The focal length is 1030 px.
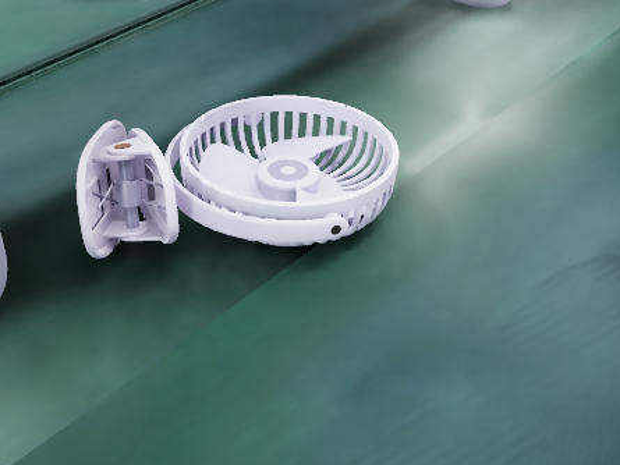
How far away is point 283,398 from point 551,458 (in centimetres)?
13.4

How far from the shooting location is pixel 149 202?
0.63m

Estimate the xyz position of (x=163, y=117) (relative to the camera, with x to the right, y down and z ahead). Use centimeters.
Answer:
(-11.6, -9.1, 80.7)

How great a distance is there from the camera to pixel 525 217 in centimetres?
66.8

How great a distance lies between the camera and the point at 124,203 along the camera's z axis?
24.65 inches

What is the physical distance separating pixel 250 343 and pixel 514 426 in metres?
0.15

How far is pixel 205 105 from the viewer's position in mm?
824

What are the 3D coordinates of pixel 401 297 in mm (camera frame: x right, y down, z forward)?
(53, 38, 599)

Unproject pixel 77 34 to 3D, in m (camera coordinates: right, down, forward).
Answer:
(-0.215, -0.184, 0.938)

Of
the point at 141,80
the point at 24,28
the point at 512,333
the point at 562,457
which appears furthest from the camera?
the point at 24,28

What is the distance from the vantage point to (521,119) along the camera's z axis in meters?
0.78

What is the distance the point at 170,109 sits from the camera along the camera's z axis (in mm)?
819

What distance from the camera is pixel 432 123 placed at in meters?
0.80

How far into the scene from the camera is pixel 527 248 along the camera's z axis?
2.100 ft

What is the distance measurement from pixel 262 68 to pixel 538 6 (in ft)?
0.95

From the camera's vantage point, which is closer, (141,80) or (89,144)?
(89,144)

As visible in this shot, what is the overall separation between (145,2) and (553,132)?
0.44 m

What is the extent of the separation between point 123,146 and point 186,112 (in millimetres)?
203

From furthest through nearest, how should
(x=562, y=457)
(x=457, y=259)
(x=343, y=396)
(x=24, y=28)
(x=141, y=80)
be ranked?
(x=24, y=28) → (x=141, y=80) → (x=457, y=259) → (x=343, y=396) → (x=562, y=457)

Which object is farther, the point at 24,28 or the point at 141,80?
the point at 24,28

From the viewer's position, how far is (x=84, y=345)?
57.8 centimetres

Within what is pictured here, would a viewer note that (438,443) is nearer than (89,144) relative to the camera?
Yes

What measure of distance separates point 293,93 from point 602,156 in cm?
25.1
